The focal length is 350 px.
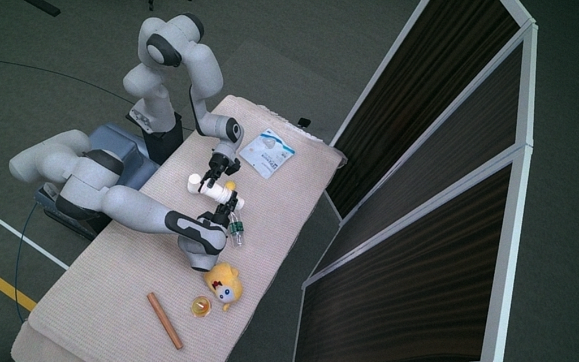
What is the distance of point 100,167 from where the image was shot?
987 mm

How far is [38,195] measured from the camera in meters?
1.815

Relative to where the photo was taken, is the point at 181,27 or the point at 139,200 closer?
the point at 139,200

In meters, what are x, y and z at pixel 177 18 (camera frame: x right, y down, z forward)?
(-0.374, -0.539, 1.166)

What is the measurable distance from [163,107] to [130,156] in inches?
11.17

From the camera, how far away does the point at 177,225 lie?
1080mm

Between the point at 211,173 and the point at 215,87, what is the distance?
34.1 centimetres

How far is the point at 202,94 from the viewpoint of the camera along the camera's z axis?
4.168 feet

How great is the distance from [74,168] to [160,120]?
708mm

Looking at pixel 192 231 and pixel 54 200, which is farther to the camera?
pixel 54 200

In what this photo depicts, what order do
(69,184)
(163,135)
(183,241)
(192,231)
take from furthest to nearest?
(163,135) → (183,241) → (192,231) → (69,184)

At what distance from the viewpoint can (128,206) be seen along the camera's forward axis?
987mm

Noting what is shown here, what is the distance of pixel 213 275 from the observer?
54.53 inches

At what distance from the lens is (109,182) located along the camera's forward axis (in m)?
1.010

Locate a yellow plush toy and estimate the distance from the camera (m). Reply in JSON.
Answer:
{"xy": [228, 280], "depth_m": 1.393}

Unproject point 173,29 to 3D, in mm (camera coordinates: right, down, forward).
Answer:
(-378, -491, 1138)

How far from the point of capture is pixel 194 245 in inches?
47.17

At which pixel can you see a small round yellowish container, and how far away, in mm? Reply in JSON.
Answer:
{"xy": [202, 306], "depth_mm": 1365}

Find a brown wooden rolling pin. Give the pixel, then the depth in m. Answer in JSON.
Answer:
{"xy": [163, 320], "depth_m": 1.342}

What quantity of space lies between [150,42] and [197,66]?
15.8 centimetres
